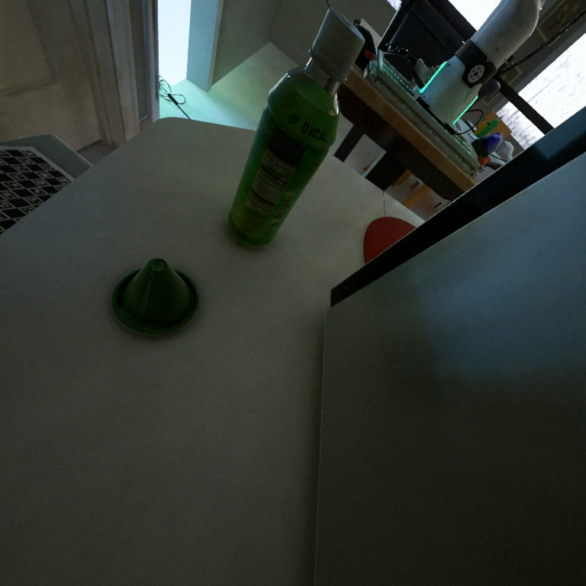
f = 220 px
Operator: By what amount is the green cone funnel located at (162, 317) deeper than the white bottle cap located at (337, 43) (mm)?
Robot: 50 mm
Operator: Distance between the surface at (49, 52) and the green cone funnel located at (162, 317) please
Report lengths in mm.
Robot: 1218 mm
Operator: Compute the depth of the green bottle located at (303, 131) in camera coordinates. Report lengths in mm.
Robot: 167 mm
Operator: From where this photo was taken, how far away is the surface at (217, 164) (mm)?
Robot: 328 mm
Operator: Find the distance between the surface at (522, 310) and the camera. Report lengths in mm.
Robot: 103 mm
Operator: How far does the camera sit from the surface at (65, 394) (mm)?
Robot: 156 mm
